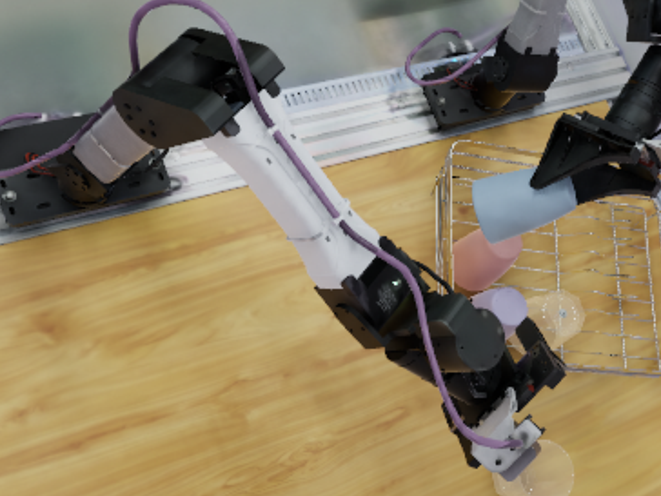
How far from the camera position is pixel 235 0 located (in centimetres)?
127.1

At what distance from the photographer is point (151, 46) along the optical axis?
1208 millimetres

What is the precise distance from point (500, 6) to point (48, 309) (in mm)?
866

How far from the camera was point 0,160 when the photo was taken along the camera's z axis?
106.8 cm

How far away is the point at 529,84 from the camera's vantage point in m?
1.191

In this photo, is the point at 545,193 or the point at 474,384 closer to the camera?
the point at 474,384

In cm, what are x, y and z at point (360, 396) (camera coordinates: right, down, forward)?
(4.0, 19.8, 112.2)

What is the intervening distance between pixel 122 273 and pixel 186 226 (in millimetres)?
103

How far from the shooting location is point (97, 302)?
3.503 feet

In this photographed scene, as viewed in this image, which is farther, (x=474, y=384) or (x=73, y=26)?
(x=73, y=26)

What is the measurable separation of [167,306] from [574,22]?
0.859 meters

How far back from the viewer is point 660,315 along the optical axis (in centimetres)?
130.5

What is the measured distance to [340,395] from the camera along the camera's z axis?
1115mm

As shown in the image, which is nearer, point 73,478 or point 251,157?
point 251,157

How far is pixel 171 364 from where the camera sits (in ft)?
3.503

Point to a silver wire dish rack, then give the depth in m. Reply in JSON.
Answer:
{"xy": [654, 373], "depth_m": 1.143}

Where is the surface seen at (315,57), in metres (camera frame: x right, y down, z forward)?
(-0.021, -0.282, 1.280)

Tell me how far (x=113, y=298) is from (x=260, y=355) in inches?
7.67

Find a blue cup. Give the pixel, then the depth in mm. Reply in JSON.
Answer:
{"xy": [509, 204], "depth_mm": 952}
